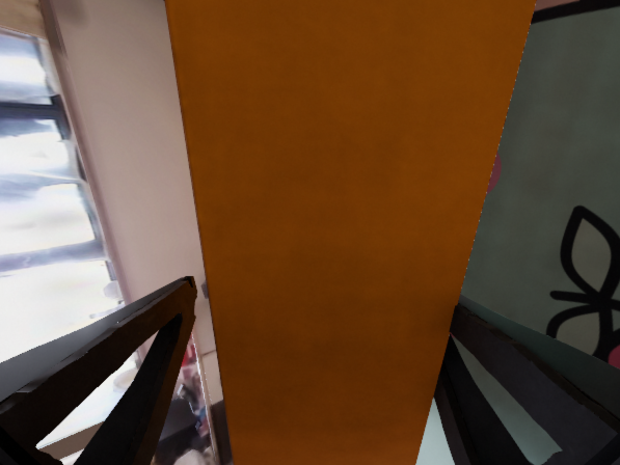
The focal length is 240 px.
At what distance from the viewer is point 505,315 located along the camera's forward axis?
11.4cm

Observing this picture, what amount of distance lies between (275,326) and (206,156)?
4.8cm

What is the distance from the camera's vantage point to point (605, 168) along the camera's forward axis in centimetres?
8.0

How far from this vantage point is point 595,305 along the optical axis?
89mm

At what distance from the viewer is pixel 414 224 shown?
2.43 inches

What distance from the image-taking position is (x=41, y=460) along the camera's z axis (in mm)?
45

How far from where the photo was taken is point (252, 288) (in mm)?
65

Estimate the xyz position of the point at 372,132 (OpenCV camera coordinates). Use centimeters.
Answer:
(1.3, -2.2, 5.3)

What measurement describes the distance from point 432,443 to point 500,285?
0.126 m

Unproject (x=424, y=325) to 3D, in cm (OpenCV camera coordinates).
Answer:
(3.4, 2.8, 7.4)

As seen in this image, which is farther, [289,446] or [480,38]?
[289,446]

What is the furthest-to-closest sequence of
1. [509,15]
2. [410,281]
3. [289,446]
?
[289,446] → [410,281] → [509,15]

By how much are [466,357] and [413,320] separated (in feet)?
0.297

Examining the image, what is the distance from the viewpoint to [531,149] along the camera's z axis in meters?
0.095

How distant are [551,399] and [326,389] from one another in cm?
5.6

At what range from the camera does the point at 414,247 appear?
0.064 meters

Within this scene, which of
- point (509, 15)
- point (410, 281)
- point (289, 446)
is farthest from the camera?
point (289, 446)

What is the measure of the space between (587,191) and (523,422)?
0.348 feet

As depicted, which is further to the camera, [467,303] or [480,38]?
[467,303]

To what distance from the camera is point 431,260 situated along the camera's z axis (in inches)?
2.59

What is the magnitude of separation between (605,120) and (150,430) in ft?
0.561

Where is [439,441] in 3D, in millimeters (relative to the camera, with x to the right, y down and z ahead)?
(82, 133, 160)

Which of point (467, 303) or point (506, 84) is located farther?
point (467, 303)
